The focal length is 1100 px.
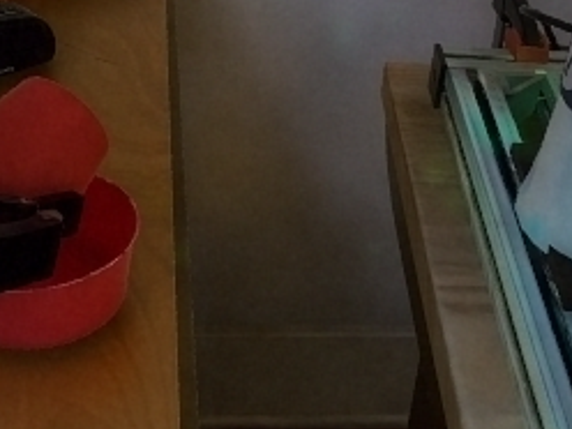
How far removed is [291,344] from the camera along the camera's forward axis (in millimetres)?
1518

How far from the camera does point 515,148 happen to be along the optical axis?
73.8 centimetres

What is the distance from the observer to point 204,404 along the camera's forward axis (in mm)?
1571

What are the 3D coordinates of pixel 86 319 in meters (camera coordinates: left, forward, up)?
(0.101, 0.556, -0.053)

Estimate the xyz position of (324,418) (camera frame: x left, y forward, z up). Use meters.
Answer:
(-0.056, 1.601, -0.299)

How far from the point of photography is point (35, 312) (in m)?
0.535

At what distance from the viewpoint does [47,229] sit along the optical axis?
1.557 feet

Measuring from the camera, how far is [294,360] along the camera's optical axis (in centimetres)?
153.6

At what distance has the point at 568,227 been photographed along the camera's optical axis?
633 millimetres

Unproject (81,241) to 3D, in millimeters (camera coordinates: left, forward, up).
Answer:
(117, 631, -15)

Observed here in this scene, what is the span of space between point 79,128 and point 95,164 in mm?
23

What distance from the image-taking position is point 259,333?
1502 mm

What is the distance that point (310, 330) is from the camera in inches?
59.57
